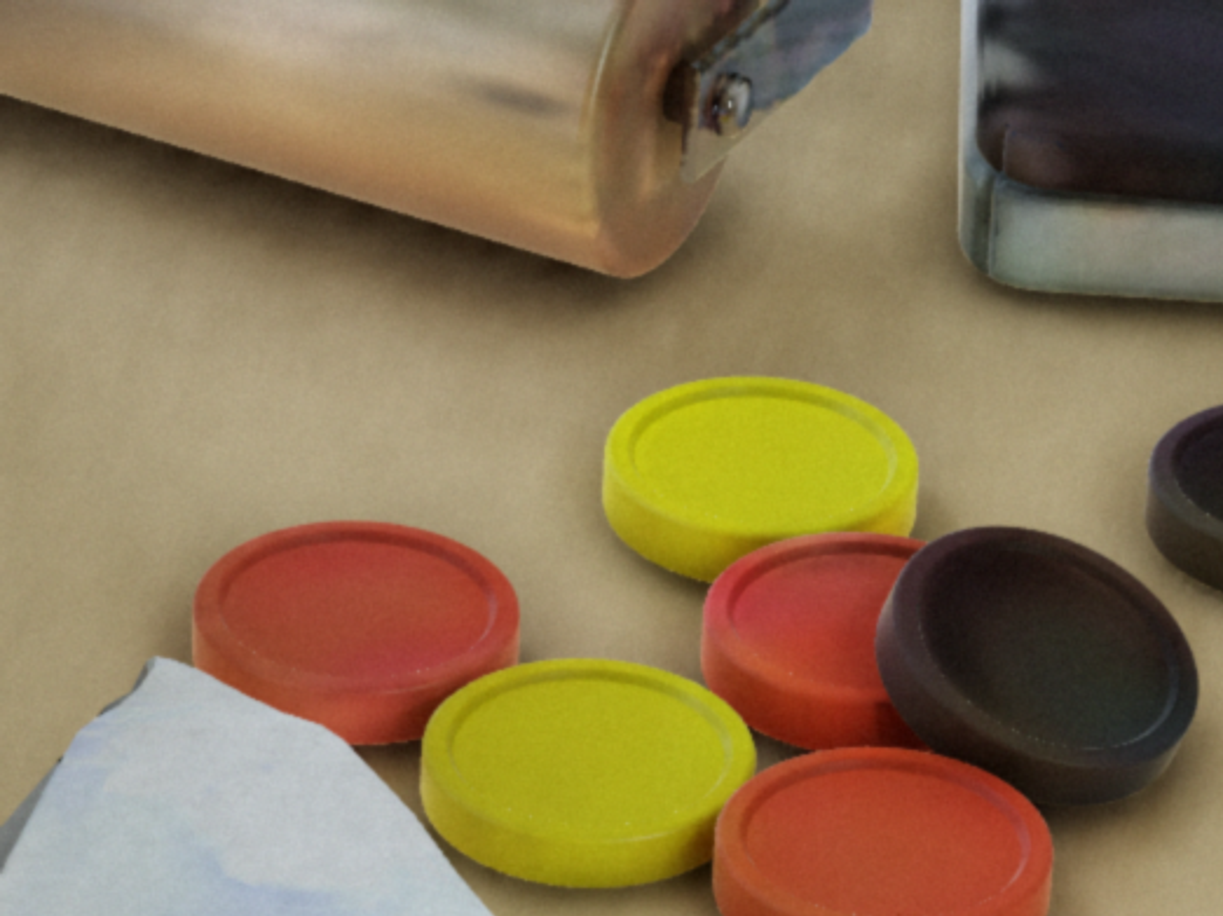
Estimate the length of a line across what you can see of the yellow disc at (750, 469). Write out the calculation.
True size ≈ 3.3 cm
Edges: (604, 505), (905, 433)
Apparent size = √((905 - 604)² + (505 - 433)²) = 309 px
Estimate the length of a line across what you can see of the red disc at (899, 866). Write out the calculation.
True size ≈ 3.2 cm
Edges: (712, 866), (1051, 866)
Apparent size = 1051 - 712 = 339 px
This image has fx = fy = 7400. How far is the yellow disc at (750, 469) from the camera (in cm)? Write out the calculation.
Depth = focal length × true size / apparent size = 7400 × 3.3 / 309 = 79.0 cm
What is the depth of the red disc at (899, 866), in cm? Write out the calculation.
Depth = focal length × true size / apparent size = 7400 × 3.2 / 339 = 69.9 cm
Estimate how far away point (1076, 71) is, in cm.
80.6
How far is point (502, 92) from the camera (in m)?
0.778
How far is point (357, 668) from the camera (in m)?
0.721
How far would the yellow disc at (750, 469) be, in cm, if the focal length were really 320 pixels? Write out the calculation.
Depth = focal length × true size / apparent size = 320 × 3.3 / 309 = 3.4 cm
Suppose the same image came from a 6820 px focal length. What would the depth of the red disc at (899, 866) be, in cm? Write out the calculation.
Depth = focal length × true size / apparent size = 6820 × 3.2 / 339 = 64.4 cm
